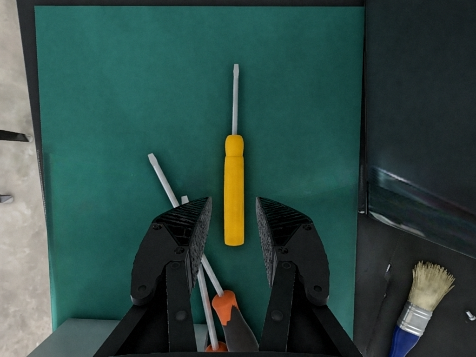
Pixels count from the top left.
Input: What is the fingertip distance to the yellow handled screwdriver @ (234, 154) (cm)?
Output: I estimate 5.4 centimetres.
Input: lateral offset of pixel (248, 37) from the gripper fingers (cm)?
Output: From here, 1.4 centimetres to the right.
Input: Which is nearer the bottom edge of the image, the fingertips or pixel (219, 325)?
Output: Pixel (219, 325) is closer to the bottom edge than the fingertips.
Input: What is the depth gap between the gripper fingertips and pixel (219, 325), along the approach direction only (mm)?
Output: Pixel (219, 325) is 5 millimetres ahead.
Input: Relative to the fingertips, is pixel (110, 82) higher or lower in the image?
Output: Pixel (110, 82) is higher in the image.
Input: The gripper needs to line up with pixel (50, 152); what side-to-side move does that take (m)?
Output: I'd say 0.179 metres to the left.
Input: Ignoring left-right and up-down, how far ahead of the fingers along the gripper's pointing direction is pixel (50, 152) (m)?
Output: 0.065 metres in the pointing direction.
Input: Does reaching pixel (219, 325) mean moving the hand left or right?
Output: Left for pixel (219, 325).
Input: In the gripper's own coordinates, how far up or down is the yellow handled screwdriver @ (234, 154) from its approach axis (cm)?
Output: It's 2.1 centimetres up in the gripper's frame.
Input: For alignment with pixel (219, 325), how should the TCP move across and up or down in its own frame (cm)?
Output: Move 1.6 centimetres to the left and 14.5 centimetres down.
